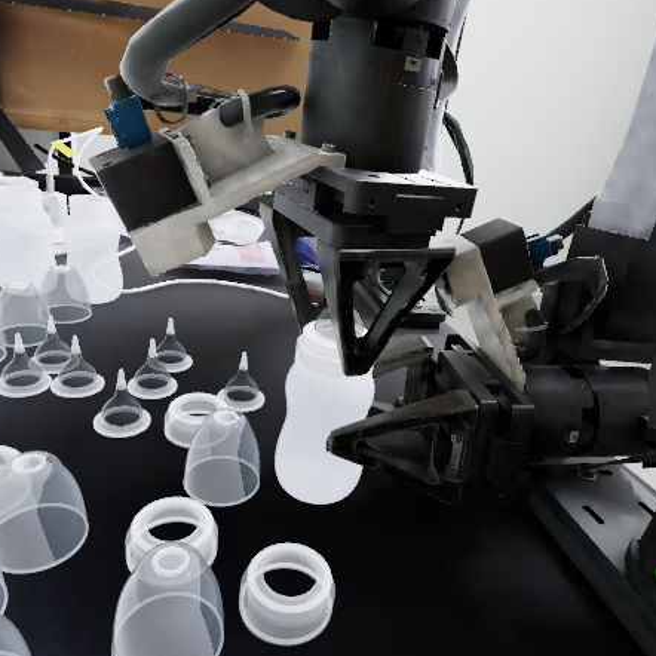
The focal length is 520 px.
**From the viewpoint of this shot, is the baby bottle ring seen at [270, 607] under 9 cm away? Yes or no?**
No.

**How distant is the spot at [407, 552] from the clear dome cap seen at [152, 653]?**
It comes to 14.0 cm.

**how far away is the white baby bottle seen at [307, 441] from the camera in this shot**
It's roughly 28.5 cm from the lens.

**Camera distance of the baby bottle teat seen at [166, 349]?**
Estimated at 42.5 cm.

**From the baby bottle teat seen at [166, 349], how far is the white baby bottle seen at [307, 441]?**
Just about 18.9 cm.

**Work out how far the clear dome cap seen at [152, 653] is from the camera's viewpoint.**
The clear dome cap seen at [152, 653] sits about 19.0 cm away.

